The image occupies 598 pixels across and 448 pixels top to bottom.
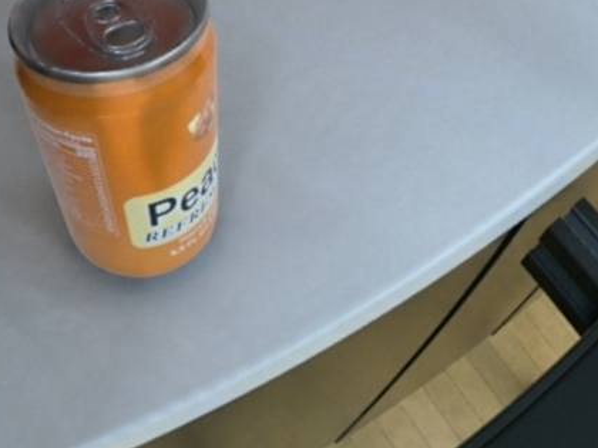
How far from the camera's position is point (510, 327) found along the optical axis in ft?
3.910

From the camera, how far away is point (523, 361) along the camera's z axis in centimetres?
115.4

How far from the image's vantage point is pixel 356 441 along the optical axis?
1035 millimetres

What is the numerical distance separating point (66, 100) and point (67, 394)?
105 mm

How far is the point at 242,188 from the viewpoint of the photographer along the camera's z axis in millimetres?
240

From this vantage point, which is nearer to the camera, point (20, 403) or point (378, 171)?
point (20, 403)

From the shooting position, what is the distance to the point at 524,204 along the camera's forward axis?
25.8 cm

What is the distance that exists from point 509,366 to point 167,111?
114.8 centimetres

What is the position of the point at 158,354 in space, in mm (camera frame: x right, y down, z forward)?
(-46, 45, 199)

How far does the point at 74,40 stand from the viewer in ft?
0.449

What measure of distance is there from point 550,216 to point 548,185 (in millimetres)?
199

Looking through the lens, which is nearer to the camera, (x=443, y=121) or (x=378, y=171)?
(x=378, y=171)

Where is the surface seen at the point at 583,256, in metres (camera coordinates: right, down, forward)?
(0.157, 0.021, 0.309)

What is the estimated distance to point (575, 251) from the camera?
12.23 inches

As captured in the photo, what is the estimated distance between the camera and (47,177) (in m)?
0.231

